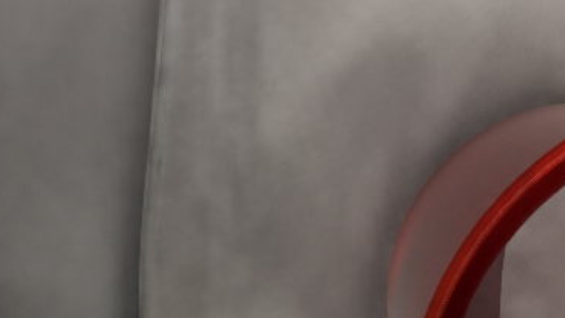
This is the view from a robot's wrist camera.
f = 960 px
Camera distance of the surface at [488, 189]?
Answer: The depth is 0.144 metres.
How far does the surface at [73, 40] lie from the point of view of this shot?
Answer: Depth: 0.198 metres.
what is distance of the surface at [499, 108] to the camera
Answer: Looks like 0.193 metres.
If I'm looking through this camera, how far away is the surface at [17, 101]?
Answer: Roughly 0.200 metres.
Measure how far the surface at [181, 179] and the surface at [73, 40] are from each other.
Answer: Close to 0.037 metres.
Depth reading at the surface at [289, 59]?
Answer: Around 0.189 metres.
